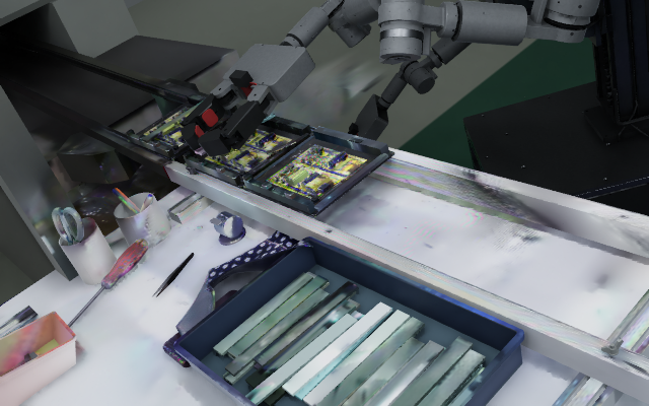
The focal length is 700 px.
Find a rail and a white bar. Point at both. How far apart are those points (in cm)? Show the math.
Rail: at (577, 221), depth ≈ 99.5 cm
White bar: at (318, 360), depth ≈ 96.8 cm
Offset across the image ≈ 41.2 cm
Depth offset = 99.5 - 96.8 = 2.7 cm
Straight-line distance = √(offset across the image² + depth offset²) = √(41.2² + 2.7²) = 41.3 cm
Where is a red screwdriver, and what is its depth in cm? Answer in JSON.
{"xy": [133, 257], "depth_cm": 131.8}
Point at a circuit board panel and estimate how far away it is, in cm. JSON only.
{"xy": [322, 167], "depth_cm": 128.1}
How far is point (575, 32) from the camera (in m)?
1.279
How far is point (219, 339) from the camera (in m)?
1.070
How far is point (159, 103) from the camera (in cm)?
197.9
